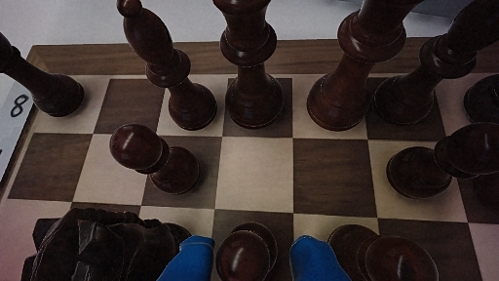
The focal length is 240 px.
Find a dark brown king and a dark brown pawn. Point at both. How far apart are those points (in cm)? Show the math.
Dark brown king: at (376, 22), depth ~ 7.4 cm
Dark brown pawn: at (139, 152), depth ~ 8.2 cm
Difference across the image ~ 8.8 cm
Depth difference = 8.2 - 7.4 = 0.8 cm
Distance = sqrt(difference across the image**2 + depth difference**2) = sqrt(8.8**2 + 0.8**2) = 8.8 cm
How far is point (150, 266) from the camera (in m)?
0.081
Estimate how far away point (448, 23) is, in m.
0.164
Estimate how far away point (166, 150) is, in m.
0.096
